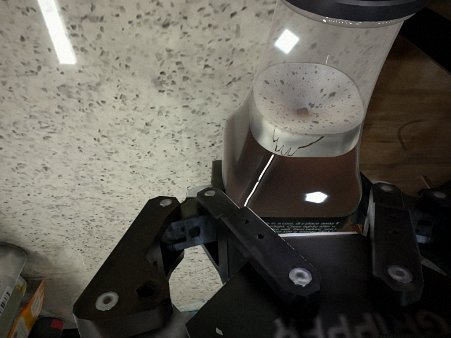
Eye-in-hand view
In the gripper's own frame, what's the up/down move from the current aim to the yellow package at pixel [27, 321] (m)? Number only. Use signs: + is up.
Answer:
-0.241
How far forward, along the gripper's axis, is the yellow package at pixel [27, 321] from the tips of the jaws (m)? Number only.
Answer:
0.087
Give me the side offset to the yellow package at pixel [27, 321], measured from the fingertips. (Unit: m) Number only. Use signs: + is right.
Answer:
-0.271
